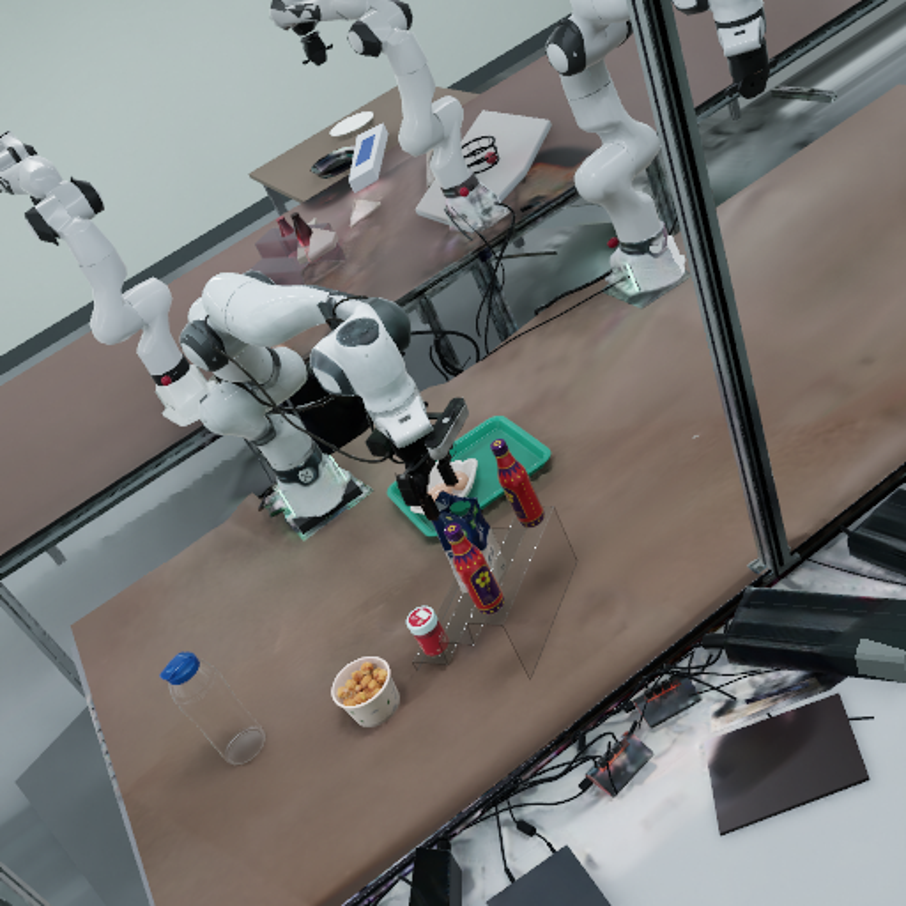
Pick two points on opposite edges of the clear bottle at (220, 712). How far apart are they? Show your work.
True span ≈ 8.3 cm
Opposite edges: (200, 729), (237, 699)
Apparent span = √((237 − 200)² + (729 − 699)²) = 48 px
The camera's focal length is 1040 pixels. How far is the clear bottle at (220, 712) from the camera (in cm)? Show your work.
Depth = focal length × true span / apparent span = 1040 × 8.3 / 48 = 179.8 cm
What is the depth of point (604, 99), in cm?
239.6
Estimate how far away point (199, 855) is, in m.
1.806
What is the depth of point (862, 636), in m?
1.573
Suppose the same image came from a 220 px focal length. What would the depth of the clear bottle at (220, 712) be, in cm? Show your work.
Depth = focal length × true span / apparent span = 220 × 8.3 / 48 = 38.0 cm
